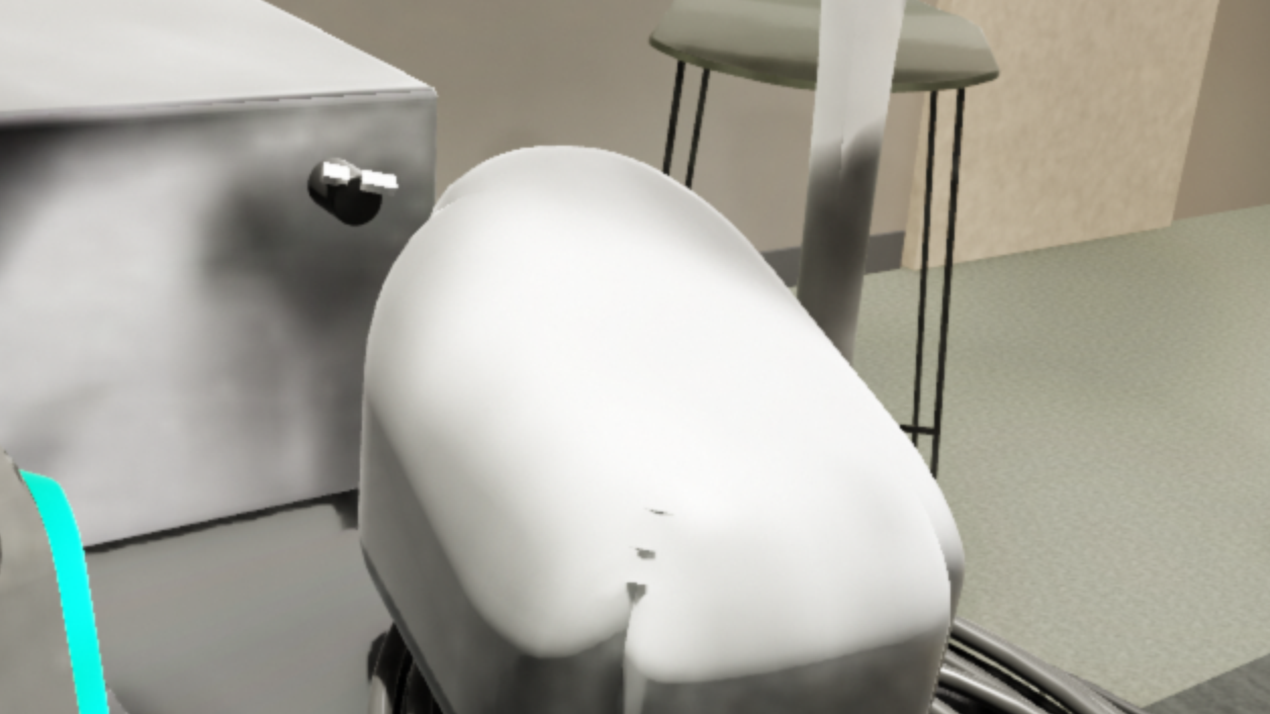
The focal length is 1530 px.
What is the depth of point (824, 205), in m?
1.462
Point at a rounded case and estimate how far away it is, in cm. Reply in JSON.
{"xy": [644, 559], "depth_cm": 27.3}
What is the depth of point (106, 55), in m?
0.419
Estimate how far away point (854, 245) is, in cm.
147.9
